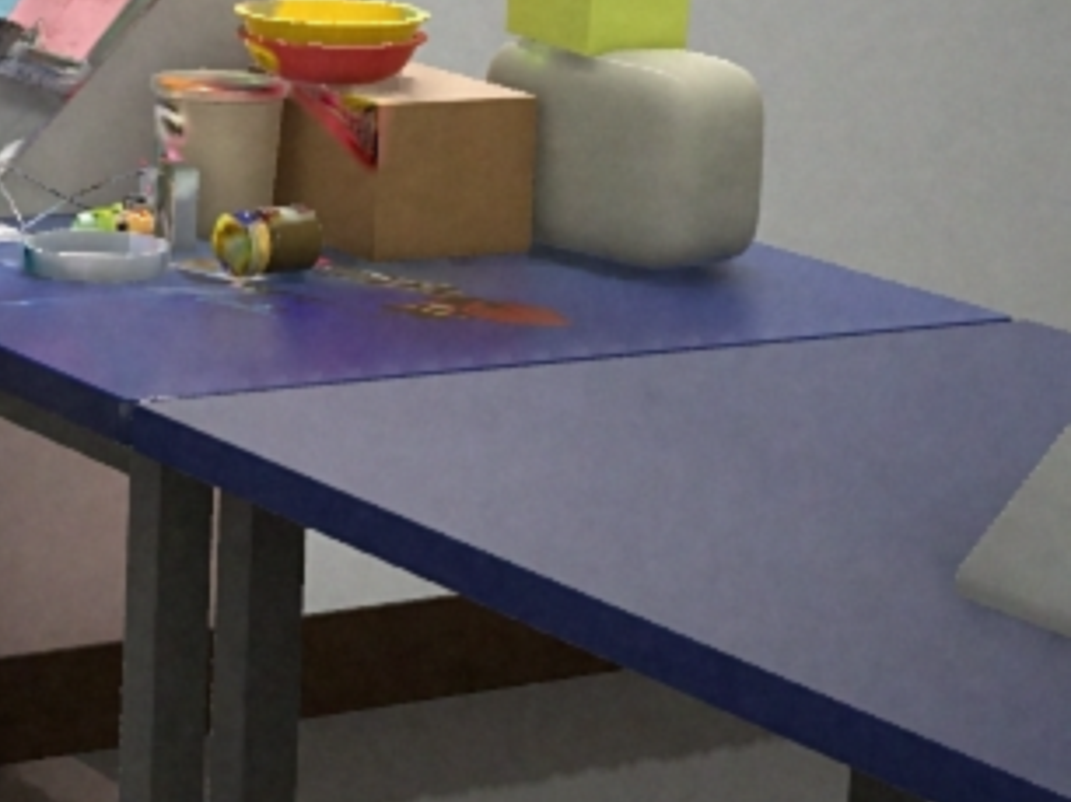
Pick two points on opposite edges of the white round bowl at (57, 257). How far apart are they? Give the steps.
Real size ≈ 10.3 cm
Opposite edges: (21, 255), (171, 255)
Size in pixels = 171 - 21 = 150 px
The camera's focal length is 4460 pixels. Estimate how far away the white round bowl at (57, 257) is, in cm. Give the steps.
Distance from the camera = focal length · real size / size in pixels = 4460 · 10.3 / 150 = 306.3 cm
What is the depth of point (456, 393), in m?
2.734
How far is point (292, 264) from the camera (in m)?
3.075
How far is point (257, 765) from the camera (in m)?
2.676
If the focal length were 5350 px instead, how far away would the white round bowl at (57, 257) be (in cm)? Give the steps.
Distance from the camera = focal length · real size / size in pixels = 5350 · 10.3 / 150 = 367.4 cm
